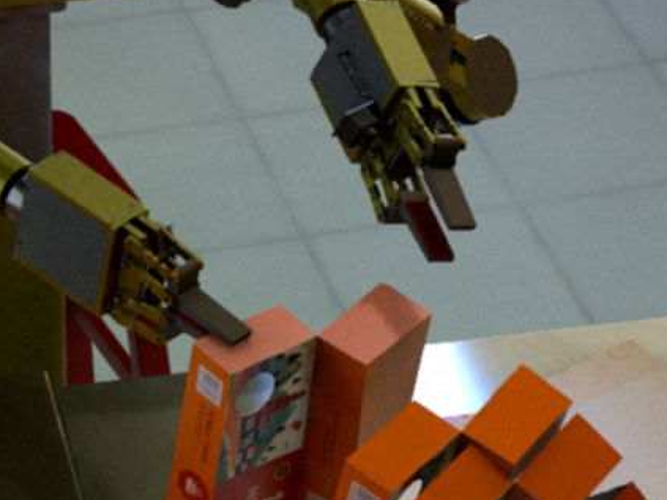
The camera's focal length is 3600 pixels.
The image puts pixel (574, 440) at a depth of 2.79 metres.
Pixel (30, 7) is at a depth of 3.30 metres.
The z-distance from the camera to pixel (16, 139) is 3.39 metres.
Seen from the camera, pixel (120, 480) lies further off than pixel (554, 459) by about 0.43 metres.
The direct distance between pixel (30, 7) and pixel (413, 207) works out to 0.63 metres.
From pixel (554, 459) to pixel (574, 440) it is 0.03 metres.
